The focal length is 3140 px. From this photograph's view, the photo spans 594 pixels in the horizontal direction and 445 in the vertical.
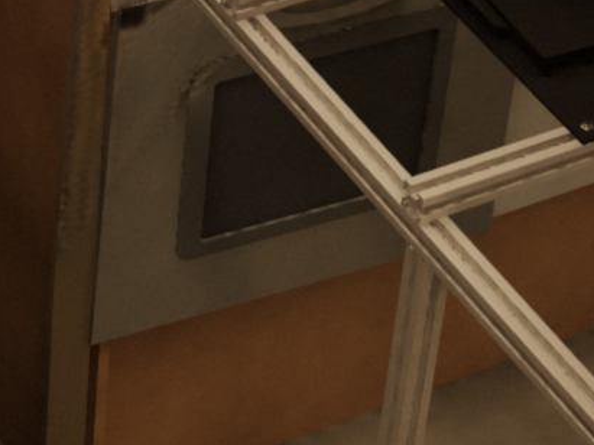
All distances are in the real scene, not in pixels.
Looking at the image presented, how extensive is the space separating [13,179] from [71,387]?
0.172 metres

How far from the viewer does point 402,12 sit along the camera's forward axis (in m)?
2.248

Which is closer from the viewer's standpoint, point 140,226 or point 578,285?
point 140,226

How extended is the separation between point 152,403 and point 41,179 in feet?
0.787

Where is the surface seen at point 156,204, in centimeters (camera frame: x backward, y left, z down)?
(-225.6, 10.1, -1.3)

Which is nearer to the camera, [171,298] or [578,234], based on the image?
[171,298]

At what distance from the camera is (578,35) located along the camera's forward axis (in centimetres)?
186.1

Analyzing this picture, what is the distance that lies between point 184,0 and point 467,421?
0.648 m

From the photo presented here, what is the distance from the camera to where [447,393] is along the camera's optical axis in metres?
2.682

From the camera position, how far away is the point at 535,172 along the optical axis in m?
1.809

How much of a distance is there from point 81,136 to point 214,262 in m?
0.191

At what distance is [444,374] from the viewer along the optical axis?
2.682 meters

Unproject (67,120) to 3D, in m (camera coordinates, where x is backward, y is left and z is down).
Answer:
(-2.164, 0.158, -0.070)

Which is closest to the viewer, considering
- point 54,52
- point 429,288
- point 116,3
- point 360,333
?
point 429,288

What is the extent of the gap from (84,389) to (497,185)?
2.091ft

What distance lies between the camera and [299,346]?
2549 mm

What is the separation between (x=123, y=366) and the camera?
2445 mm

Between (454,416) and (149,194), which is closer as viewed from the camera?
(149,194)

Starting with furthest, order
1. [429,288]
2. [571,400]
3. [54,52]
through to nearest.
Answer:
[54,52] > [429,288] > [571,400]

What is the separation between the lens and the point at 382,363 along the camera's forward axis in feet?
8.608

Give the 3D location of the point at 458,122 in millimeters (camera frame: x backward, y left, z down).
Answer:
(-2352, -121, -75)

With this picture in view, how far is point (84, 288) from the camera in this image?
2.282 meters
